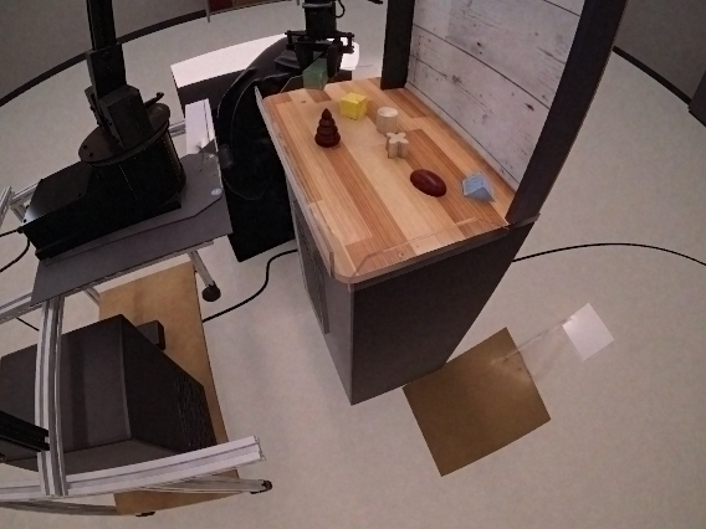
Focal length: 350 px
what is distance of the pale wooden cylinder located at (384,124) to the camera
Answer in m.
0.441
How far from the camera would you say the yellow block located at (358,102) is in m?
0.456
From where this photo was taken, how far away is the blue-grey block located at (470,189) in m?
0.378
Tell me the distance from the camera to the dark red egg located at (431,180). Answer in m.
0.376
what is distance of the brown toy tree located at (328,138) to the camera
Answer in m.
0.422
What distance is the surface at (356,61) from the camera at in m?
0.739
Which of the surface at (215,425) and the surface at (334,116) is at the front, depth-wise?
surface at (334,116)
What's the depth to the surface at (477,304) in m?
0.526
